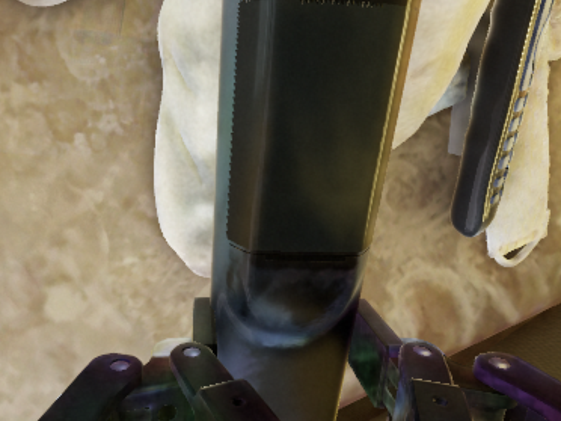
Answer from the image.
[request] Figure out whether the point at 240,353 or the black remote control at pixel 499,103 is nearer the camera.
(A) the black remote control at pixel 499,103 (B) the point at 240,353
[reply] B
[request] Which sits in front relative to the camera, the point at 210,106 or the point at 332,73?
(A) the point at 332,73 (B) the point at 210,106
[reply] A
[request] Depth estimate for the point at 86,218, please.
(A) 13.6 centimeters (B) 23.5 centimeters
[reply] B
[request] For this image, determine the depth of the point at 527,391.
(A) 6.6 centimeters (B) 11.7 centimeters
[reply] B
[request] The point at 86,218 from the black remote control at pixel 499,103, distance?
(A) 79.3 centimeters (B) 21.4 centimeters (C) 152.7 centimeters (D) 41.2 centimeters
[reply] B
